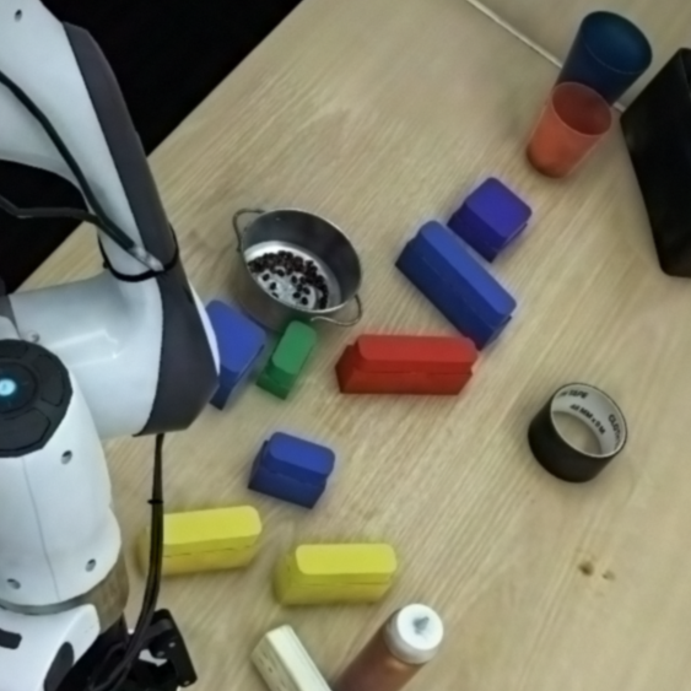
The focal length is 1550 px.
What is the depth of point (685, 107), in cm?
170.7
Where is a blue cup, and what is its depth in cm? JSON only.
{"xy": [595, 44], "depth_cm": 173.7}
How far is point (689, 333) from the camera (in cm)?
170.4
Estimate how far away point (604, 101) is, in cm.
169.2
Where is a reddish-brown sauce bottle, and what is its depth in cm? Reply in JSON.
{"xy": [383, 674], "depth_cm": 125.0}
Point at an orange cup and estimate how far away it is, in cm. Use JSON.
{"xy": [548, 152], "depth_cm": 169.4}
